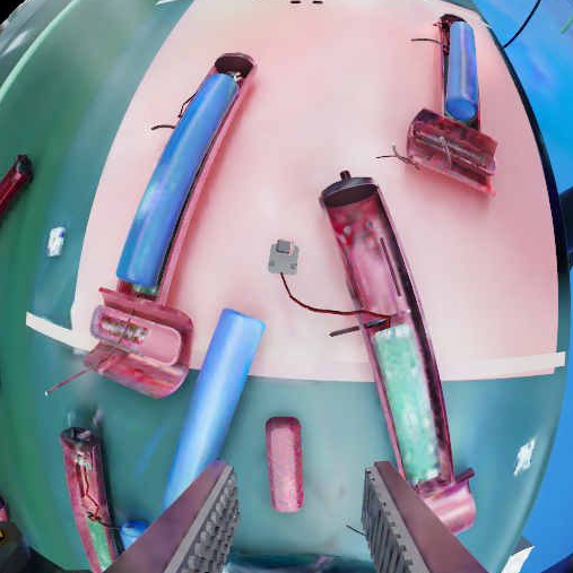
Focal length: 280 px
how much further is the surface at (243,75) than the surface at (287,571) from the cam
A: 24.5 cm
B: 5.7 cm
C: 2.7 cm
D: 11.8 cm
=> B: 5.7 cm
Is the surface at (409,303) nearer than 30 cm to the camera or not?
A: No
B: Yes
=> B: Yes
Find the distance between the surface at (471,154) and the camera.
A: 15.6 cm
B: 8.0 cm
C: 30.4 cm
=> A: 15.6 cm
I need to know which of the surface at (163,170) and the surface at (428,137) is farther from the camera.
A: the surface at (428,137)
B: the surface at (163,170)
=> A: the surface at (428,137)
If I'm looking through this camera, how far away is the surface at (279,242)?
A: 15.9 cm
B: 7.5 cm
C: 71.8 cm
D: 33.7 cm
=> A: 15.9 cm
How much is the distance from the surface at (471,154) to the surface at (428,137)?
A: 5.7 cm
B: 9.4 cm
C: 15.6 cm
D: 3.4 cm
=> D: 3.4 cm
